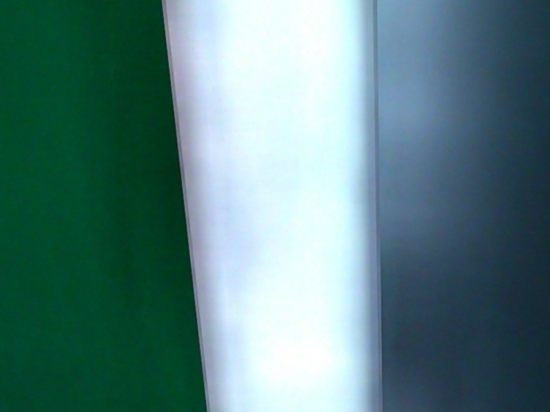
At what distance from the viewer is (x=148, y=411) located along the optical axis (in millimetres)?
206

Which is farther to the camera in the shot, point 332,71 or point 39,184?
point 39,184

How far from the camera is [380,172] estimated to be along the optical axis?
17.3cm

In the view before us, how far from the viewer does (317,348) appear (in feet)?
0.61

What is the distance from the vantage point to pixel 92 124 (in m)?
0.18

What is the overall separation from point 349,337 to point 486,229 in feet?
0.14

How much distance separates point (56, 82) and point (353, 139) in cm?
7.0

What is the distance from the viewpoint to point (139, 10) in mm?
169

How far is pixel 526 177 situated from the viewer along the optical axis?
0.17 meters

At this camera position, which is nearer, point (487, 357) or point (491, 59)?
point (491, 59)

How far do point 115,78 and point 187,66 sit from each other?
2.1 centimetres

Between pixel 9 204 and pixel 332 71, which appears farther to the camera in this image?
pixel 9 204

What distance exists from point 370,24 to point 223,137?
4.0 cm

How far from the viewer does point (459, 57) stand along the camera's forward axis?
0.16 m

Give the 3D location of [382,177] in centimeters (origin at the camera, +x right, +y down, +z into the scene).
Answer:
(2.4, -0.7, 17.3)

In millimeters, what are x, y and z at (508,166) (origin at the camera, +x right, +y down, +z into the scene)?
(52, -9, 171)

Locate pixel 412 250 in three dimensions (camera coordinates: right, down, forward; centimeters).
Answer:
(3.2, 1.1, 17.9)

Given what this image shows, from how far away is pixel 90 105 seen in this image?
6.96 inches

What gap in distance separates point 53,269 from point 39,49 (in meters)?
0.06

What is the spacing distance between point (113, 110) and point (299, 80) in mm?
46

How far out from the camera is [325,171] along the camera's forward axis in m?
0.17
